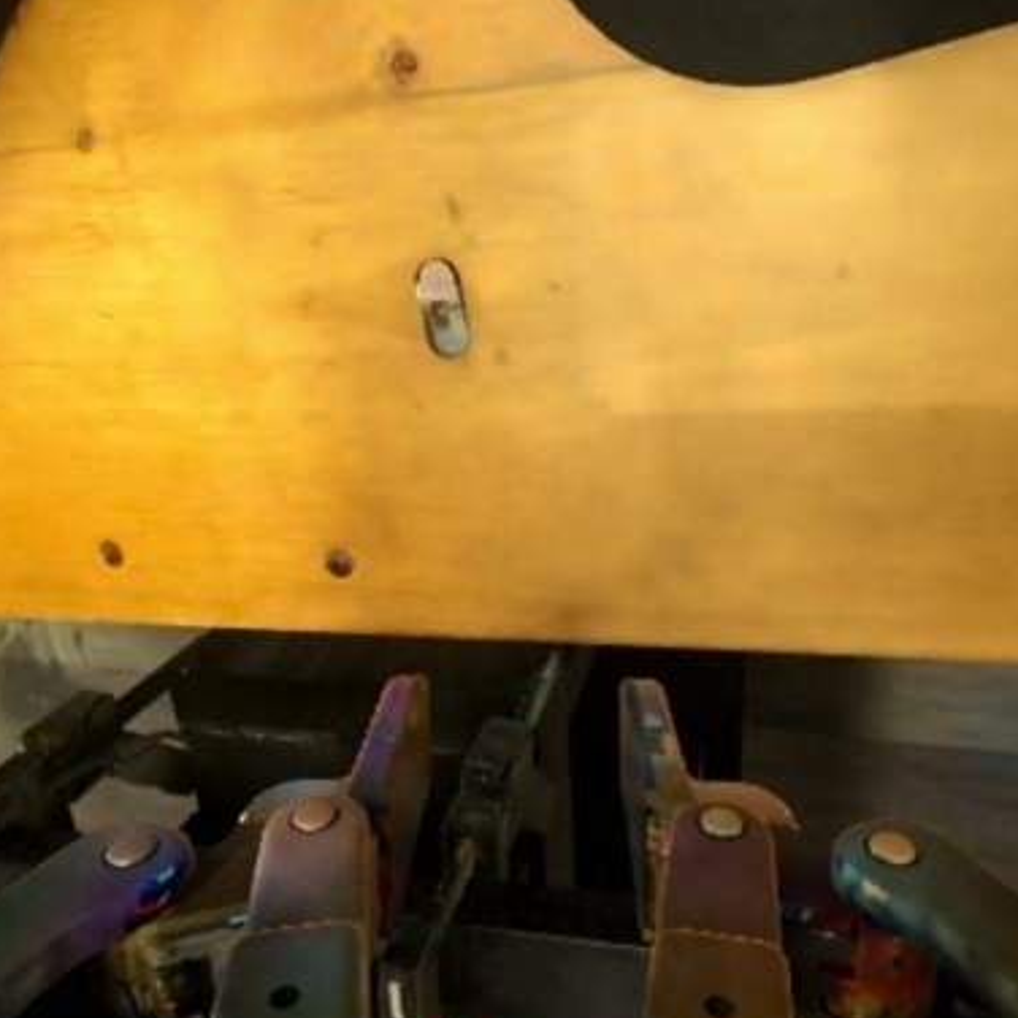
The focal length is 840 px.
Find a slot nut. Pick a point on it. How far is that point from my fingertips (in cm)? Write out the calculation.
Where the fingertips would meet: at (526, 729), depth ≈ 14.5 cm
Slot nut: at (445, 277), depth ≈ 20.5 cm
Ahead = object depth - fingertip depth = 20.5 - 14.5 = 6.0 cm
Right of the fingertips ≈ -2.1 cm
Down from the fingertips ≈ -9.6 cm
Distance = sqrt(ahead^2 + right^2 + down^2) = sqrt(6.0^2 + (-2.1)^2 + (-9.6)^2) = 11.5 cm
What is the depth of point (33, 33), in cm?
21.0
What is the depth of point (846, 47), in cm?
16.9
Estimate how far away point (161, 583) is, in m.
0.267
